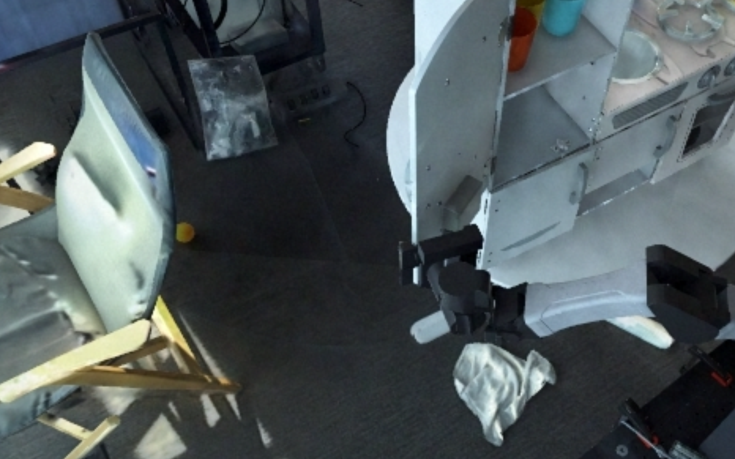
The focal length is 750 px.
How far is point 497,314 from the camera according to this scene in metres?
1.061

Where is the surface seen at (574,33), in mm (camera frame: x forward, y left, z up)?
(1305, -367, 345)

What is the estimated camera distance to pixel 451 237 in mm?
1059

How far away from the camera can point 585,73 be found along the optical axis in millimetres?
1399

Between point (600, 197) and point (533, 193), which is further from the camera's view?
point (600, 197)

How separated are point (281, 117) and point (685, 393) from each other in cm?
198.6

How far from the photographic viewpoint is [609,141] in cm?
150.0

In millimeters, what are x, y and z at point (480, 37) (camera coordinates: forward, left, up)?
(1031, -156, 263)

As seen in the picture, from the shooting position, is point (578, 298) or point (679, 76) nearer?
point (578, 298)

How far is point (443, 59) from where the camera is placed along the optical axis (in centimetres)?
95.7

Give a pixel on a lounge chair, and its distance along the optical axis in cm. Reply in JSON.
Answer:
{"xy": [22, 338], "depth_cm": 205.4}

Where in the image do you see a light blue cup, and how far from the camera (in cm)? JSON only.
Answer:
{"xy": [565, 22], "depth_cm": 127.3}

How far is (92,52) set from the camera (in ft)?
6.156

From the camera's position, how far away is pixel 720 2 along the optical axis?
1.561 metres

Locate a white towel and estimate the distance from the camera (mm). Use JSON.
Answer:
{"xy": [510, 387], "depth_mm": 2316}

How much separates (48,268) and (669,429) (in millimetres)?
1688

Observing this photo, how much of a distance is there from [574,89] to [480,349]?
1162 millimetres

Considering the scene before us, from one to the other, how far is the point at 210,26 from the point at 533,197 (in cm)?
162.4

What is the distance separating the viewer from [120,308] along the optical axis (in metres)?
1.975

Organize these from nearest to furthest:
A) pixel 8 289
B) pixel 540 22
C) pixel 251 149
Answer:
pixel 540 22 < pixel 8 289 < pixel 251 149
